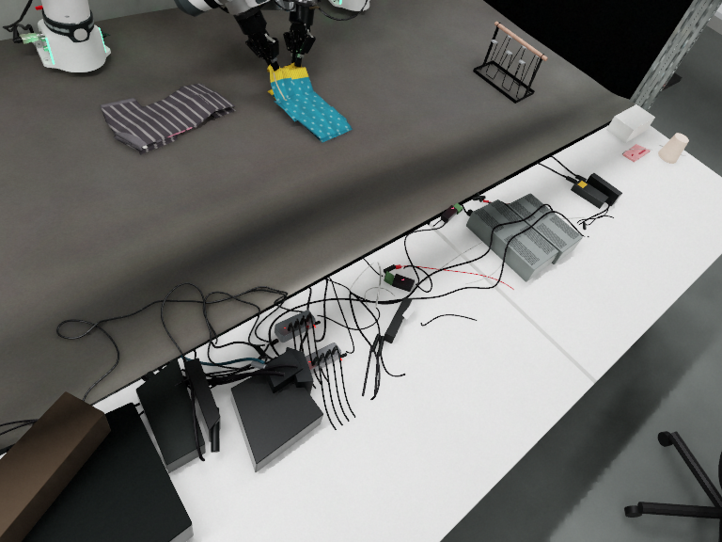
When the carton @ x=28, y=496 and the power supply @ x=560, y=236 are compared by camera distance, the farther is the power supply.
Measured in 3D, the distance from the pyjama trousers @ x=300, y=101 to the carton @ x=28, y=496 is 1.3 meters.
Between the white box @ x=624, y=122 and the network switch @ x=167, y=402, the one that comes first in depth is the network switch.
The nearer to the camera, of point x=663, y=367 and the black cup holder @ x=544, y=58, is the black cup holder @ x=544, y=58.
